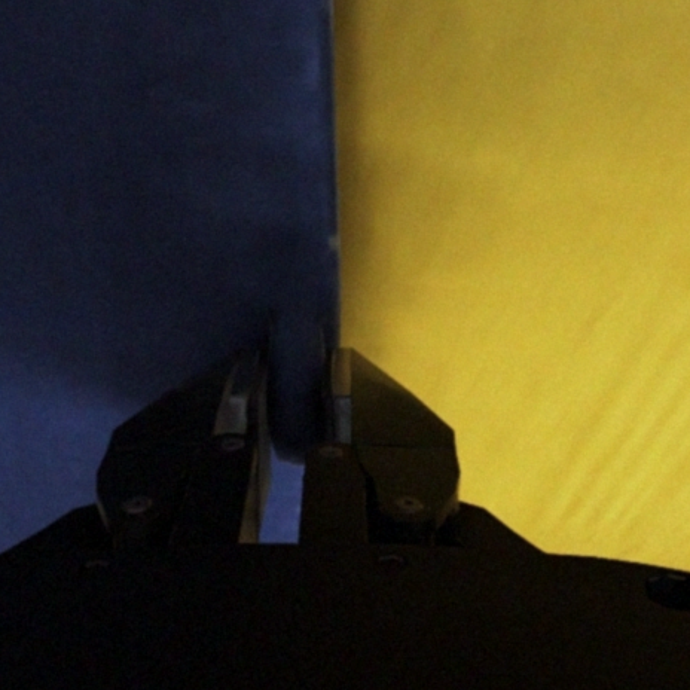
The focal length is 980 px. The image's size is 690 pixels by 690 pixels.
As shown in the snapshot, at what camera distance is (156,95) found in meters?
0.14

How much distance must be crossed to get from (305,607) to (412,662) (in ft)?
0.03

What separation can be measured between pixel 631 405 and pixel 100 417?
10.7cm

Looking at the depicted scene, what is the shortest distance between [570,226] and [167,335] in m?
0.07

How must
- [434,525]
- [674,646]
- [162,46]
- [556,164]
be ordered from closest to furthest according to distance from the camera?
1. [674,646]
2. [434,525]
3. [162,46]
4. [556,164]

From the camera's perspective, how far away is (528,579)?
8.0 centimetres

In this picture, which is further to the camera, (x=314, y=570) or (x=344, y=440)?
(x=344, y=440)

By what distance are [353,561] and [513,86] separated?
9.5 cm

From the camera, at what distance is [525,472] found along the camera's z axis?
0.22 metres

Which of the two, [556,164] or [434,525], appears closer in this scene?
[434,525]

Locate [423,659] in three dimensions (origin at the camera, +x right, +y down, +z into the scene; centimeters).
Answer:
(0.6, 2.2, 7.0)

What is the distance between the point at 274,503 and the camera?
0.21 meters

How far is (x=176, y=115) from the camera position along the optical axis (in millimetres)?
145

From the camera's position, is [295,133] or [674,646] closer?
[674,646]

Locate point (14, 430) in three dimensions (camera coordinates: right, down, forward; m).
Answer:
(-0.065, 0.017, 0.194)

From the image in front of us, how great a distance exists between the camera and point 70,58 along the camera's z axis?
0.458 ft

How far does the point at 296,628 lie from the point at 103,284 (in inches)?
4.12

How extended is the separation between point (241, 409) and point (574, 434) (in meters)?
0.09

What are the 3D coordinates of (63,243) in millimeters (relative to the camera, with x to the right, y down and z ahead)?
(-47, -17, 161)

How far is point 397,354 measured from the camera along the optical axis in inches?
7.58

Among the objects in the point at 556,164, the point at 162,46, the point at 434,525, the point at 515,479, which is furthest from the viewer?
the point at 515,479

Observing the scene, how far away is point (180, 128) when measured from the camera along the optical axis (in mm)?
146

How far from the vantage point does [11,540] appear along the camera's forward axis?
0.725ft
